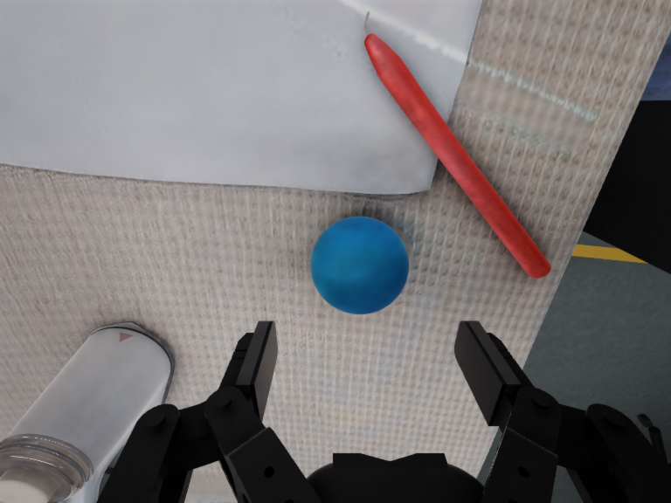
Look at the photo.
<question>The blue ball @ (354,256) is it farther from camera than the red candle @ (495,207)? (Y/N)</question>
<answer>N.</answer>
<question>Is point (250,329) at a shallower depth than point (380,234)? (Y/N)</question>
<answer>N.</answer>
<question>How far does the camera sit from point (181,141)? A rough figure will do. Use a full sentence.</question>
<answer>The camera is separated from point (181,141) by 19 cm.</answer>
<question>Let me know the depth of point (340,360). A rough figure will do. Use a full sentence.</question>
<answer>The picture puts point (340,360) at a depth of 27 cm.</answer>
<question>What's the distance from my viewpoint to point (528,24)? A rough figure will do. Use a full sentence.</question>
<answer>Point (528,24) lies at roughly 16 cm from the camera.</answer>
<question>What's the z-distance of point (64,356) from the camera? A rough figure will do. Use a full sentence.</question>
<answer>The scene depth at point (64,356) is 27 cm.</answer>
